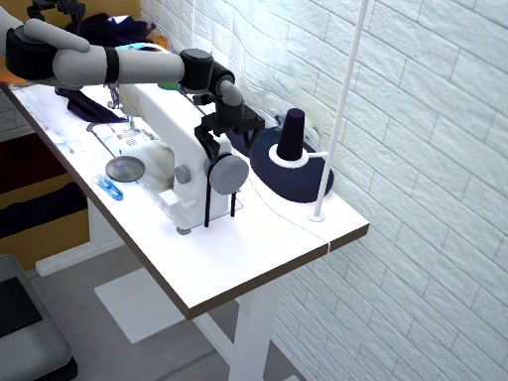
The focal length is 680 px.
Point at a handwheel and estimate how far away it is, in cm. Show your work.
Position in the image: (224, 183)
Endpoints: (214, 189), (244, 160)
Span in the image = √((244 − 214)² + (189 − 160)²) = 42 px
Actual span ≈ 9.0 cm
Distance from the camera = focal length × actual span / span in the image = 680 × 9.0 / 42 = 145.7 cm
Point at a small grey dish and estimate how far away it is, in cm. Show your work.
Position in the image: (122, 170)
Endpoints: (105, 169), (145, 169)
Span in the image = 145 − 105 = 40 px
Actual span ≈ 10.1 cm
Distance from the camera = focal length × actual span / span in the image = 680 × 10.1 / 40 = 171.7 cm
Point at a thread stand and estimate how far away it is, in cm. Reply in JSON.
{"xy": [320, 217], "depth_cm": 164.5}
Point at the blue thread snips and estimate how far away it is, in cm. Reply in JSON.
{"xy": [110, 193], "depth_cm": 162.5}
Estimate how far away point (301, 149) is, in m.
1.481
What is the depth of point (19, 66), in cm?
112.5
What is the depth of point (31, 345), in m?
1.938
